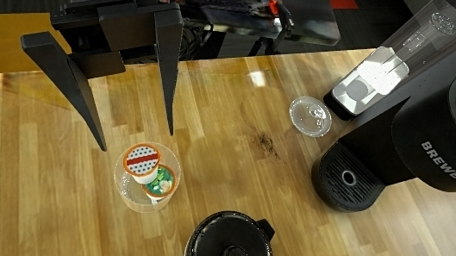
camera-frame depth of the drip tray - 50.6 cm
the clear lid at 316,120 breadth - 9.3 cm
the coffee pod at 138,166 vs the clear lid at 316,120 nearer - The coffee pod
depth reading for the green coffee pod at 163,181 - 41.0 cm
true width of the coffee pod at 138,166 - 4.7 cm
